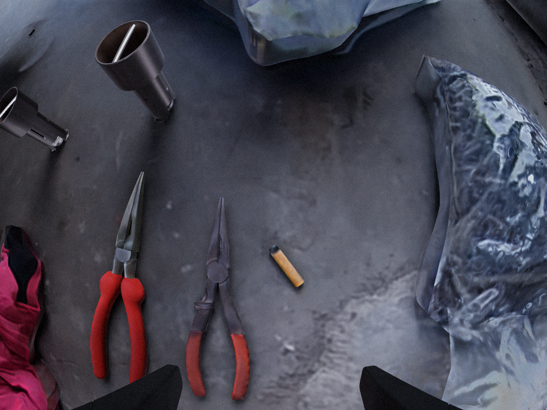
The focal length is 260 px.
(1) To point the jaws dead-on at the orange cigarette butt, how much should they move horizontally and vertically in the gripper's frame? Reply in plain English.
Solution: Relative to where the gripper currently aims, the orange cigarette butt lies 0.019 metres to the right and 0.003 metres up.
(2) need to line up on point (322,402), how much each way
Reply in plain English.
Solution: Pointing the fingers straight at point (322,402) calls for a shift of 0.041 metres to the right and 0.103 metres down.
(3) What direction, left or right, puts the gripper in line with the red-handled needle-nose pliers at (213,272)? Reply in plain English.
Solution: Horizontally, the red-handled needle-nose pliers at (213,272) are offset from the gripper to the left.
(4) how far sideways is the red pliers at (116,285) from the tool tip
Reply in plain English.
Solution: With respect to the gripper tips, the lateral displacement of the red pliers at (116,285) is 0.128 metres to the left.
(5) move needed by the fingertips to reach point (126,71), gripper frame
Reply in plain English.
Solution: The hand-frame displacement from the fingertips to point (126,71) is 0.095 metres to the left, 0.146 metres up and 0.063 metres forward.
